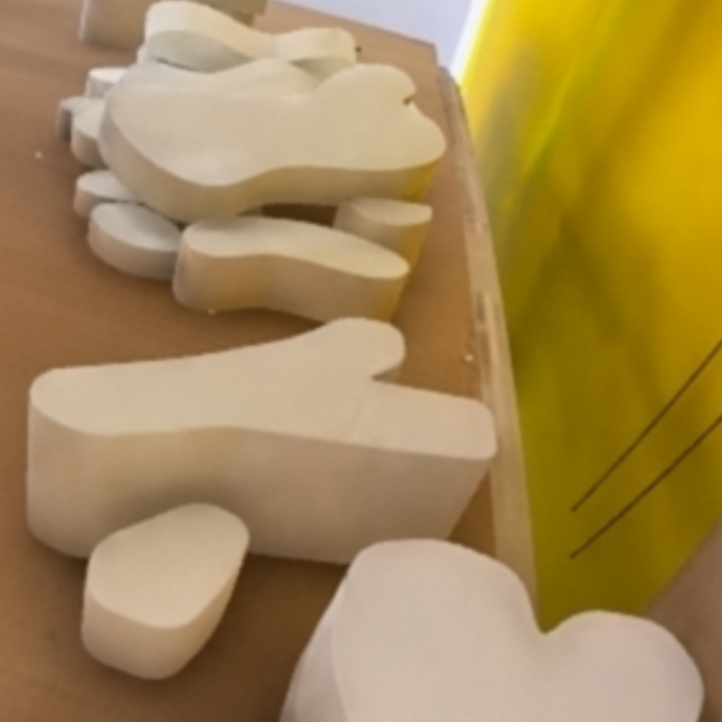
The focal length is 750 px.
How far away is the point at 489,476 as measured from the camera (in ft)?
0.427

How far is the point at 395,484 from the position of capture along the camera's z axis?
9.5 cm

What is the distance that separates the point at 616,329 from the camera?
263 mm

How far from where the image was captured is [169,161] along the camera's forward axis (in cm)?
13.5

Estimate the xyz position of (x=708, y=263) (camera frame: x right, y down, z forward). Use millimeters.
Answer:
(103, -25, 206)

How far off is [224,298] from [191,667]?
76 mm

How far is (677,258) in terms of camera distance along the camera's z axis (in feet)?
0.744

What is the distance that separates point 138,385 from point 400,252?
0.286 ft

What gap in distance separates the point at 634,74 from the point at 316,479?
0.898ft

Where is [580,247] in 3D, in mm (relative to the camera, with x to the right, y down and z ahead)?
(98, -48, 321)

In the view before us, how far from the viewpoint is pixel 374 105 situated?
0.541 feet

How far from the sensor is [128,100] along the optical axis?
0.137 metres

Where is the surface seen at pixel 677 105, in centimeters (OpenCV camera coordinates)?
(11.7, -8.8, 24.7)

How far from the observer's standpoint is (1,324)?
0.399 ft

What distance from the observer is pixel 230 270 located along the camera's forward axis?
139 mm

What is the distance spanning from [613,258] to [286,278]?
0.178 metres

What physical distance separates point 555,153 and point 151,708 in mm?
373
